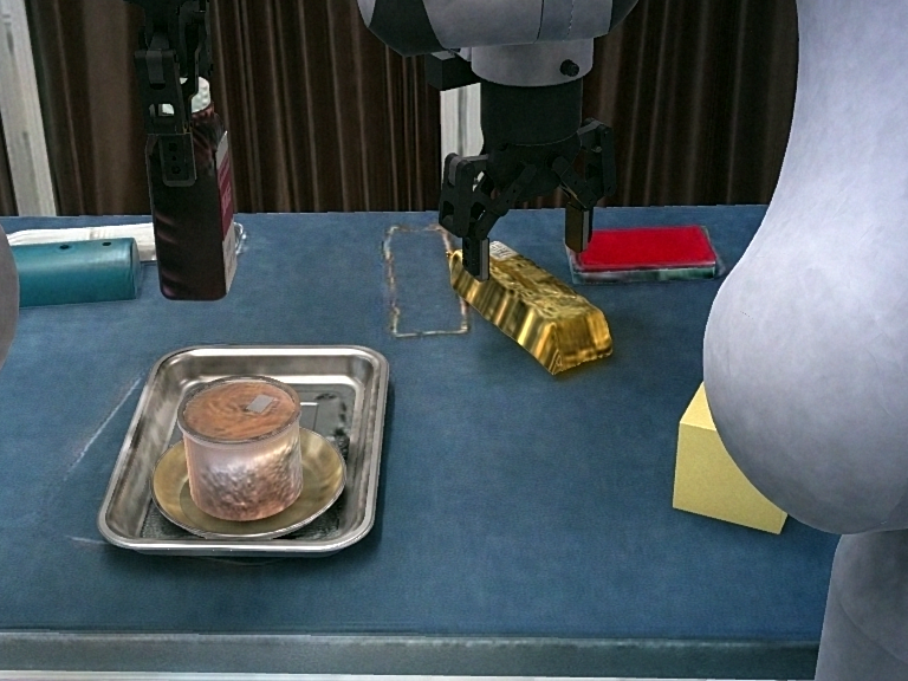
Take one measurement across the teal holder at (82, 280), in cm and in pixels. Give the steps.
Actual span ≈ 5.6 cm
Opposite edges: (74, 241), (78, 303)
Span in pixels = sqrt((78 - 74)^2 + (303 - 241)^2) = 62 px
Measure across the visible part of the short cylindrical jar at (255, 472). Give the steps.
Actual span ≈ 7.7 cm
Opposite edges: (189, 480), (302, 468)
Span in pixels = sqrt((302 - 189)^2 + (480 - 468)^2) = 114 px
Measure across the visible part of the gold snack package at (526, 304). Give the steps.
Actual span ≈ 5.9 cm
Opposite edges: (503, 332), (552, 275)
Span in pixels = sqrt((552 - 503)^2 + (332 - 275)^2) = 75 px
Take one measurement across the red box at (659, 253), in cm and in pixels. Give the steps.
Actual span ≈ 12.4 cm
Opposite edges: (567, 258), (713, 251)
Span in pixels = sqrt((713 - 567)^2 + (258 - 251)^2) = 146 px
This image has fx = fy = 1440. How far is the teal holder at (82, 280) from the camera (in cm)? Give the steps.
Depth = focal length * actual span / span in pixels = 1440 * 5.6 / 62 = 130.1 cm
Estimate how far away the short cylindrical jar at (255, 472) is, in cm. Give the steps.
Depth = focal length * actual span / span in pixels = 1440 * 7.7 / 114 = 97.3 cm
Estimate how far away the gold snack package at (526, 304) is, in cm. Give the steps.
Depth = focal length * actual span / span in pixels = 1440 * 5.9 / 75 = 113.3 cm
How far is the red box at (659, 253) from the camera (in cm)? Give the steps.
Depth = focal length * actual span / span in pixels = 1440 * 12.4 / 146 = 122.3 cm
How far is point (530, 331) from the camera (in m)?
1.12
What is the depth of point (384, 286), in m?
1.24
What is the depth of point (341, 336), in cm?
117.4
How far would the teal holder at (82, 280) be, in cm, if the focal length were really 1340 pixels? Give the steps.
Depth = focal length * actual span / span in pixels = 1340 * 5.6 / 62 = 121.0 cm
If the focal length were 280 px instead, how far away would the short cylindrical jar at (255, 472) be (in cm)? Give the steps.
Depth = focal length * actual span / span in pixels = 280 * 7.7 / 114 = 18.9 cm
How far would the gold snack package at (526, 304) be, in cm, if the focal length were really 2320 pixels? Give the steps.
Depth = focal length * actual span / span in pixels = 2320 * 5.9 / 75 = 182.5 cm
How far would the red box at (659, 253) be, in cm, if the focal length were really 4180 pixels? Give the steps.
Depth = focal length * actual span / span in pixels = 4180 * 12.4 / 146 = 355.0 cm
